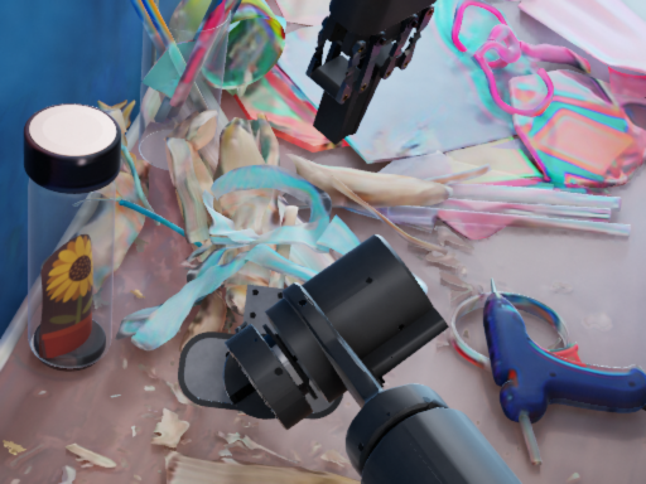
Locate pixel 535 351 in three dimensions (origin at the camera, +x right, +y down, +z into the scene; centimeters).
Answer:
(15.5, 7.9, 169.8)

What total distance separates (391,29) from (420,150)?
1.148 feet

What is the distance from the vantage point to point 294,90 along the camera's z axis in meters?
1.979

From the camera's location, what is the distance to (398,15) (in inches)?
61.25

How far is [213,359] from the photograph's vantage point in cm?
137.1

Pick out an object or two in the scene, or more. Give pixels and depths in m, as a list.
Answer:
- coral packet [587,112]: 1.992 m
- clear bottle [72,231]: 1.589 m
- light blue ribbon [148,329]: 1.660 m
- blue glue gun [531,377]: 1.679 m

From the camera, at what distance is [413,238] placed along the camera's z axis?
71.12 inches

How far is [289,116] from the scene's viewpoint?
1945 mm

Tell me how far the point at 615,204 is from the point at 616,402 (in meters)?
0.250

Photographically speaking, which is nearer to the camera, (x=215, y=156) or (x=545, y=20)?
(x=215, y=156)

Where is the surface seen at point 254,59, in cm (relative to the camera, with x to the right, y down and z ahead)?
(-5.8, -15.4, 197.3)

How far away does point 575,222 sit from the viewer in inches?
73.51

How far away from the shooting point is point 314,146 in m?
1.916

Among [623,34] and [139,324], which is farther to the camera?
[623,34]

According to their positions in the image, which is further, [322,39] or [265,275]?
[265,275]

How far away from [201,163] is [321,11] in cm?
32.3

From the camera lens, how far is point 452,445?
3.712ft

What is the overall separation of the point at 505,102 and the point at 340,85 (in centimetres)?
44.0
